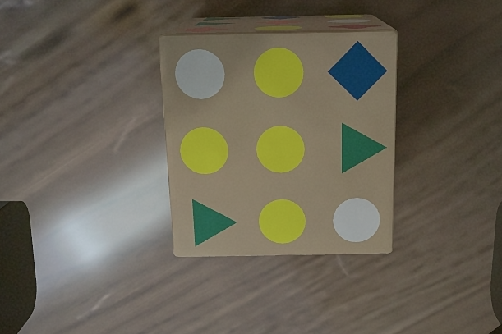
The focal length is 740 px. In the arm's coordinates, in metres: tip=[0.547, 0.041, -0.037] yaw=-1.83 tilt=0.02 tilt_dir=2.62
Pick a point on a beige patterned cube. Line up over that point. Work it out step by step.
Beige patterned cube: pixel (251, 161)
Where the gripper would land: (270, 179)
Error right in the image ≈ -0.005 m
Error up in the image ≈ 0.005 m
Image right, in the arm's axes = (cos(yaw), sin(yaw)) = (cos(-1.83), sin(-1.83)) = (-0.256, -0.967)
Image up, in the arm's axes = (-sin(yaw), cos(yaw)) = (0.967, -0.256)
Move = error right · image right + error up · image up = -0.005 · (-0.256, -0.967) + 0.005 · (0.967, -0.256) = (0.006, 0.004) m
Target = tip + move = (0.547, 0.041) + (0.006, 0.004) = (0.553, 0.045) m
Length of the move = √(0.006² + 0.004²) = 0.007 m
Lined up already (within 0.02 m)? 0.007 < 0.02, so yes
